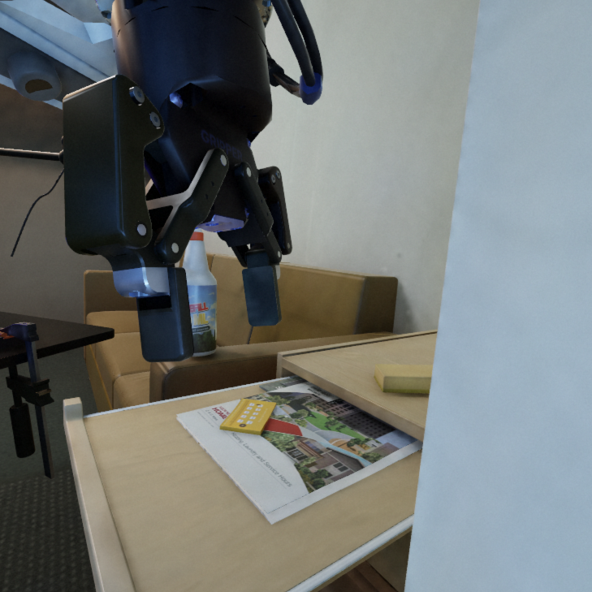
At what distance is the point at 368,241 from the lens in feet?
4.048

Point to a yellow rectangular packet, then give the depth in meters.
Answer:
[248, 410], 0.500 meters

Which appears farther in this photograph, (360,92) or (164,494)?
(360,92)

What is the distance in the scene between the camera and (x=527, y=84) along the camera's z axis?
0.096m

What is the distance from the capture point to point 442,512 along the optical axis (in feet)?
0.389

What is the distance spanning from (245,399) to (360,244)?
857 millimetres

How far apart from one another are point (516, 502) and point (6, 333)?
70.2 centimetres

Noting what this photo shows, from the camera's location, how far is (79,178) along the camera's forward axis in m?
0.125

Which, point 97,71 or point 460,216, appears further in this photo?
point 97,71

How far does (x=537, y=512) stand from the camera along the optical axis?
95 millimetres

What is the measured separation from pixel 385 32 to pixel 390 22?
0.089ft

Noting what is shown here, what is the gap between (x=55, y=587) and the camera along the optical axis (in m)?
0.964

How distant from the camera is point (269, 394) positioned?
562 millimetres

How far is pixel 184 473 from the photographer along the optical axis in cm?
36.6

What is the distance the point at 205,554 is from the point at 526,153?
0.317 meters

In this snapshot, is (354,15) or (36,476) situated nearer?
(354,15)

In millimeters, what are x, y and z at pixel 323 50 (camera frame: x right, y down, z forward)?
(107, -950, 1420)

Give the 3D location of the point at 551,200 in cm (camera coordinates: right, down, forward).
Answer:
(6.4, -2.4, 9.2)
